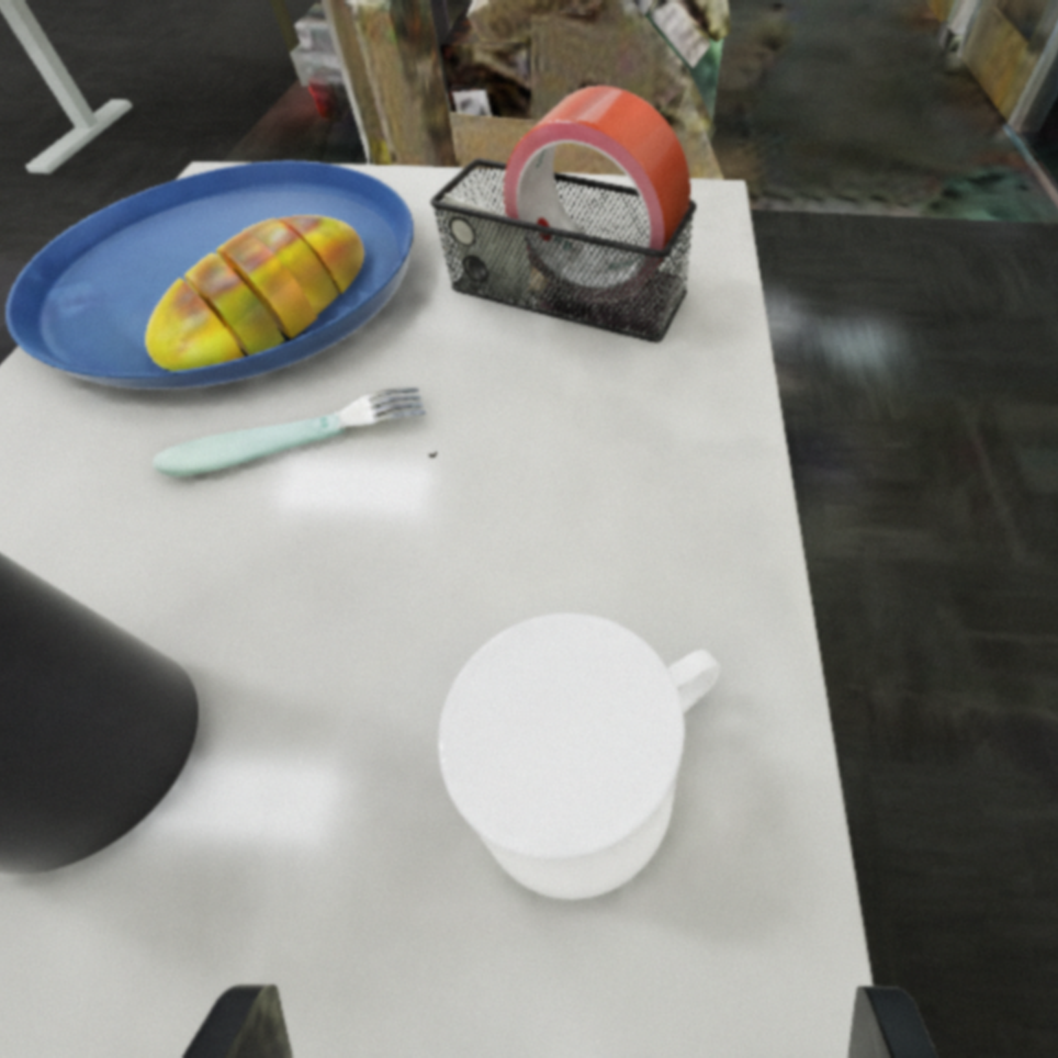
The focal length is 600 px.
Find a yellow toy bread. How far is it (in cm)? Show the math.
Pixel: (232, 298)
Edge pixels: (156, 363), (349, 226)
Span in the image = √((349 − 156)² + (363 − 226)²) = 237 px
True span ≈ 14.6 cm
Distance from the camera = focal length × true span ÷ span in the image = 600 × 14.6 ÷ 237 = 37.0 cm
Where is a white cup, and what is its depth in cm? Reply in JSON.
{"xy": [533, 739], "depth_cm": 15.9}
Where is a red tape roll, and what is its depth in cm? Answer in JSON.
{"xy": [662, 158], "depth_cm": 31.6}
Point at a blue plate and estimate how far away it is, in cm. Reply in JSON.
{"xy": [131, 259], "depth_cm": 41.4}
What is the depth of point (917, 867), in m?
1.141
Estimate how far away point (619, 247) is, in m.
0.330
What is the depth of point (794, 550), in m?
0.289
